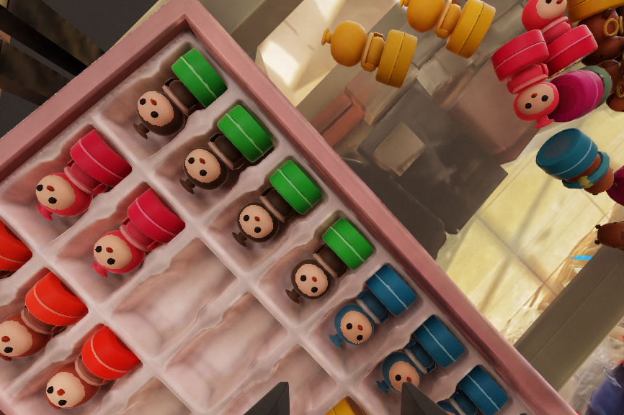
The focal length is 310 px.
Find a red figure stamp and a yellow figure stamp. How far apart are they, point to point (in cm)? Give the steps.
Red figure stamp: pixel (540, 99), depth ≈ 14.2 cm
Yellow figure stamp: pixel (370, 52), depth ≈ 14.0 cm
Difference in the image plane ≈ 8.1 cm
Depth difference = 14.2 - 14.0 = 0.2 cm
Total distance = sqrt(difference in the image plane^2 + depth difference^2) = sqrt(8.1^2 + 0.2^2) = 8.1 cm
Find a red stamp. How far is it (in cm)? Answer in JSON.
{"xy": [77, 380], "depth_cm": 12.7}
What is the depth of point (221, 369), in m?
0.147
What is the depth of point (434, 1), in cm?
13.9
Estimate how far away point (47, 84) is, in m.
0.534
